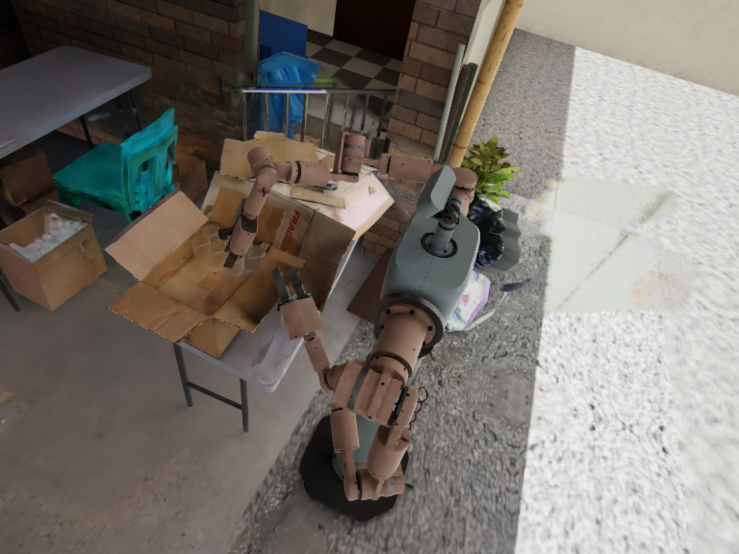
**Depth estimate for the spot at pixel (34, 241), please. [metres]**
2.25

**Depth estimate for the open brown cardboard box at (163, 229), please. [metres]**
1.51

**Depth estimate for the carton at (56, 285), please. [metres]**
2.28

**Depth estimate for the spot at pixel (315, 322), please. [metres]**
1.29

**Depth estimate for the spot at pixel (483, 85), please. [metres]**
2.10

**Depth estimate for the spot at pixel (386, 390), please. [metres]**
0.88

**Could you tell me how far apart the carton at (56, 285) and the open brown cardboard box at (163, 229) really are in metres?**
1.18

